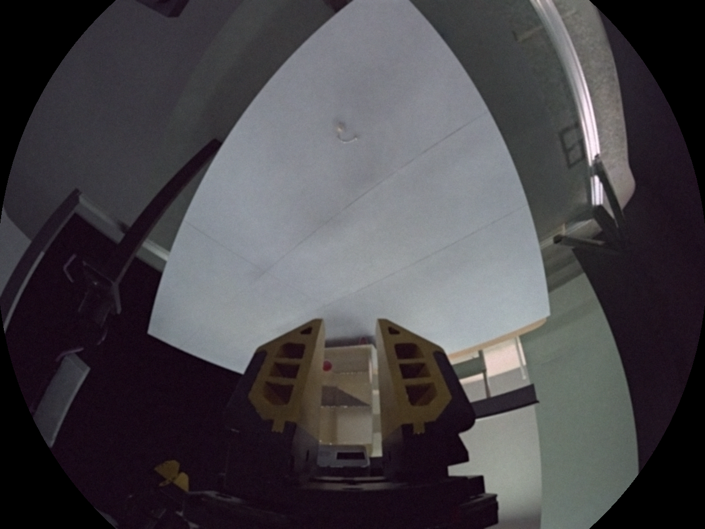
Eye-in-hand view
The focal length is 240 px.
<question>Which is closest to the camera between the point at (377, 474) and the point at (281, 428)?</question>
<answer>the point at (281, 428)</answer>
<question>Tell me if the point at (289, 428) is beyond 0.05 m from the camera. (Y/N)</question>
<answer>Y</answer>
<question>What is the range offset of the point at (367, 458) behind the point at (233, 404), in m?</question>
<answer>0.054 m, approximately.</answer>
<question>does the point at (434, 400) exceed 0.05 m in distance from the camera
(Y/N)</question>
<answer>Y</answer>
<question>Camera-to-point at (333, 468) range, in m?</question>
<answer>Depth: 0.107 m.</answer>
